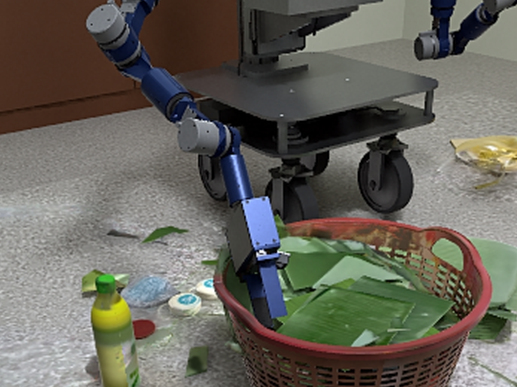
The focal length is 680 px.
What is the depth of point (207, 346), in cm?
136.2
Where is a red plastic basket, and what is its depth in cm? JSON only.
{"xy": [322, 229], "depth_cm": 133.3}
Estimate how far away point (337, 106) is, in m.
1.528
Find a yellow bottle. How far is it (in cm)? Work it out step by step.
Position in the image: (118, 365)
Endpoints: (95, 346), (135, 340)
Span in the image = √((135 - 95)² + (346 - 340)²) = 40 px
Real span ≈ 6.9 cm
Distance = focal length × real span / span in the image = 680 × 6.9 / 40 = 117.3 cm
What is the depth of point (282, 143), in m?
1.505
